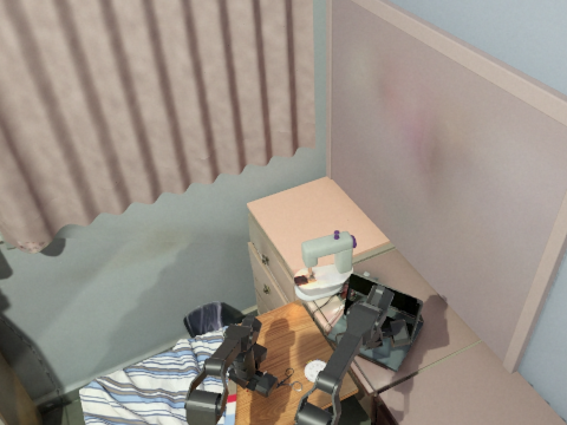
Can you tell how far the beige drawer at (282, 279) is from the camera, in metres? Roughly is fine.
2.1
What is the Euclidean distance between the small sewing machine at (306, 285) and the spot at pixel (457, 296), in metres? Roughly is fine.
0.5
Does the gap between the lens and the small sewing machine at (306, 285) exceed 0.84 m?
Yep
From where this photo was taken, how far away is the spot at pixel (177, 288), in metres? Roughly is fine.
2.4
